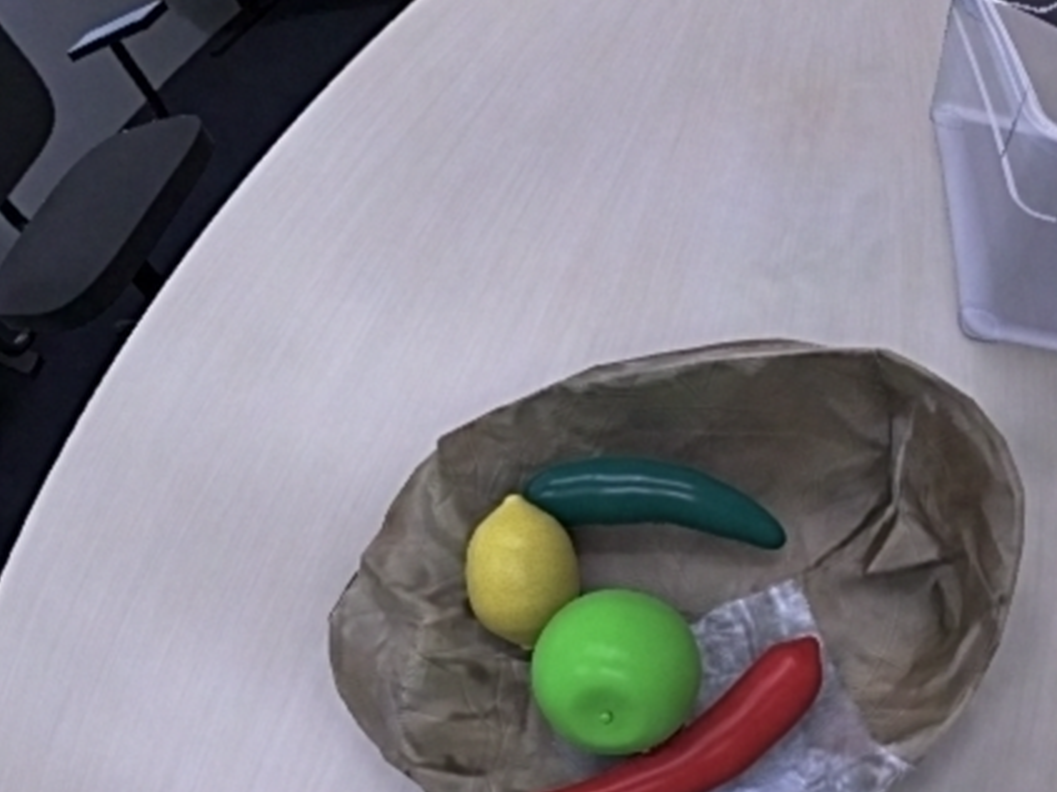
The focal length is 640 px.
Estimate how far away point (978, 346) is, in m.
0.215
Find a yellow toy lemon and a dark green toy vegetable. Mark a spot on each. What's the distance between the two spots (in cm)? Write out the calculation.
Yellow toy lemon: at (508, 548), depth ≈ 16.7 cm
Dark green toy vegetable: at (640, 480), depth ≈ 18.3 cm
Difference across the image ≈ 4.0 cm
Depth difference = 18.3 − 16.7 = 1.6 cm
Distance = √(difference across the image² + depth difference²) = √(4.0² + 1.6²) = 4.3 cm
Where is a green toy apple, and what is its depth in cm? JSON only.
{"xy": [628, 653], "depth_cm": 13.9}
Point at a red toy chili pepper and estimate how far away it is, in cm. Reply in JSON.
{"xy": [708, 748], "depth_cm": 14.0}
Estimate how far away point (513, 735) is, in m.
0.159
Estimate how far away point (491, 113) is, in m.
0.343
